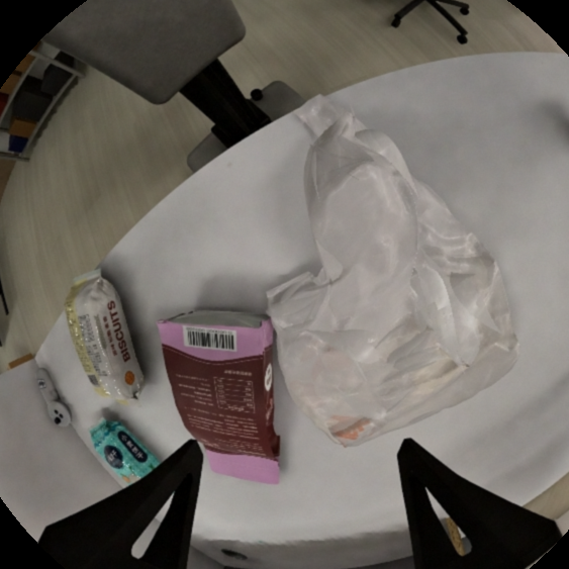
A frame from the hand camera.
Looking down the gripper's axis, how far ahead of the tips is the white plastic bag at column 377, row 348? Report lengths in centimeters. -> Roughly 9 cm ahead of the tips.
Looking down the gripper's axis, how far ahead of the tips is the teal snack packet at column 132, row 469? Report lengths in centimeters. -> Roughly 8 cm ahead of the tips.
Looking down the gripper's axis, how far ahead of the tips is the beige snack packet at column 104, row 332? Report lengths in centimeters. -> Roughly 11 cm ahead of the tips.
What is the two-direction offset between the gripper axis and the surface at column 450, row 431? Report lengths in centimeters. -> You'd move 17 cm right and 12 cm down.
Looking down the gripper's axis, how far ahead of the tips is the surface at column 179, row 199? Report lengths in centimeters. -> Roughly 16 cm ahead of the tips.
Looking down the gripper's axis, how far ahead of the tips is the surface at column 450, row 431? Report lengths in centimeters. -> Roughly 9 cm ahead of the tips.
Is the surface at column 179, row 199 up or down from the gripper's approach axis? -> Shift up.
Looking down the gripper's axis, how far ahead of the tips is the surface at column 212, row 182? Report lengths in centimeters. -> Roughly 16 cm ahead of the tips.
